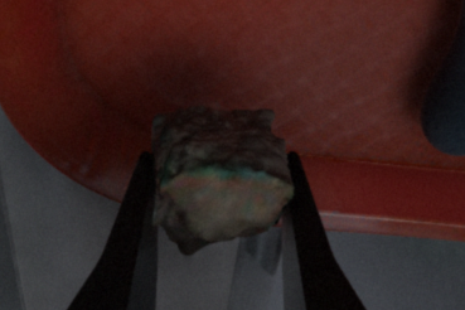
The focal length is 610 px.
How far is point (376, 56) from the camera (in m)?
0.169
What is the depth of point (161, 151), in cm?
12.9
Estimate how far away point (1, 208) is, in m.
0.232
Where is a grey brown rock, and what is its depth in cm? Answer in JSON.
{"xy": [194, 192], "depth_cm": 12.4}
